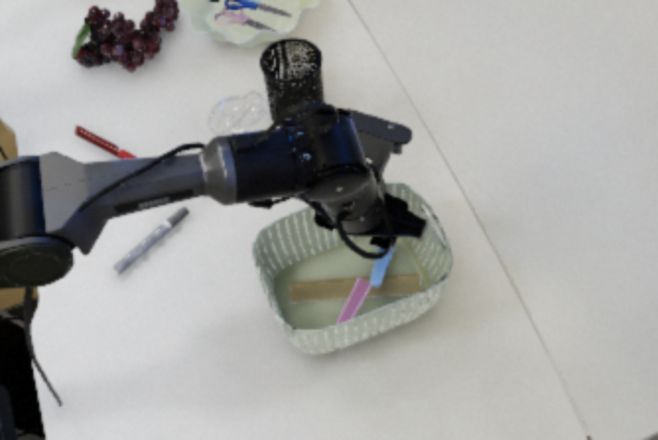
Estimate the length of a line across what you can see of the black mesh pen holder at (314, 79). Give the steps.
True span ≈ 7.8 cm
Edge pixels: (264, 82), (320, 70)
Apparent span = √((320 - 264)² + (82 - 70)²) = 57 px
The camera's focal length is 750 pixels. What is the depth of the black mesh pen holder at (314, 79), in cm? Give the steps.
Distance from the camera = focal length × true span / apparent span = 750 × 7.8 / 57 = 102.6 cm
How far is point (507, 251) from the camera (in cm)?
90.6
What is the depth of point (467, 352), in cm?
85.0
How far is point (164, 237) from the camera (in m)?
0.978
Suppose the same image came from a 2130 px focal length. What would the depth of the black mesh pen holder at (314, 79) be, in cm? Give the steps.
Distance from the camera = focal length × true span / apparent span = 2130 × 7.8 / 57 = 291.5 cm
